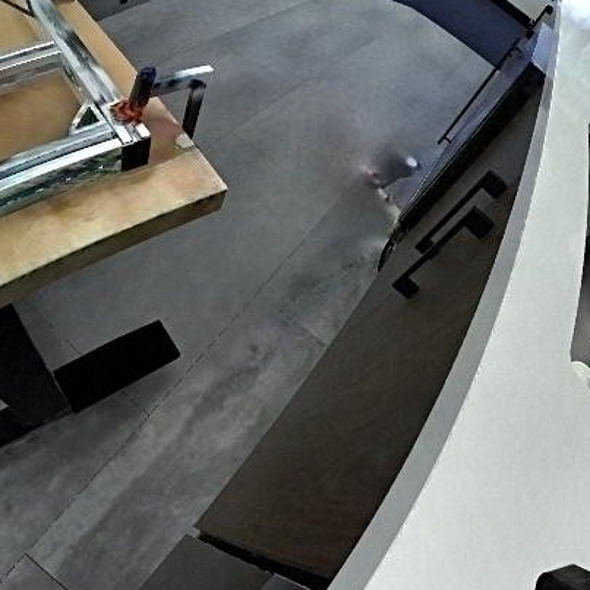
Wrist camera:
Is the distance from the camera to the spot at <454, 567> greater than the distance to the spot at <18, 369>? (yes/no)

No

Tell me the distance from the camera to the spot at <195, 136>. In centimetres, please.

Roughly 146.1 cm

I want the depth gap: how far behind the spot at <393, 397> is the spot at <371, 214>? In centimetres, please.

Roughly 113.1 cm

Compute the norm of the vector from the spot at <195, 136> to the spot at <505, 277>. In centimetres, please.

Roughly 133.3 cm

The spot at <148, 401> and the spot at <454, 567>: distance? In centimetres, please.

Roughly 92.9 cm

Find the distance between the spot at <148, 401> and the camera. In centimetres, please.

Roughly 102.4 cm

